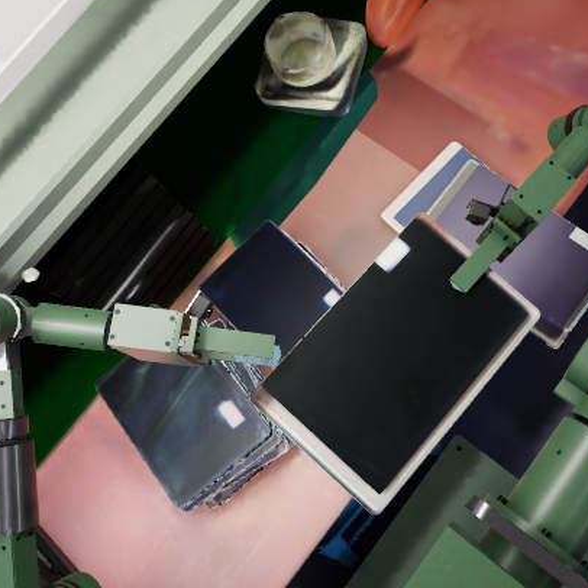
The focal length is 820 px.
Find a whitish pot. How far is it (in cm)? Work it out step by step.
Pixel: (332, 52)
Edge pixels: (263, 54), (360, 75)
Apparent size = √((360 - 263)² + (75 - 54)²) = 99 px
True size ≈ 17.4 cm
Depth = focal length × true size / apparent size = 820 × 17.4 / 99 = 144.1 cm
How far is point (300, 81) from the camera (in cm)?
141.2
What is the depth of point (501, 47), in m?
1.449
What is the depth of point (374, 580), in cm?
160.9
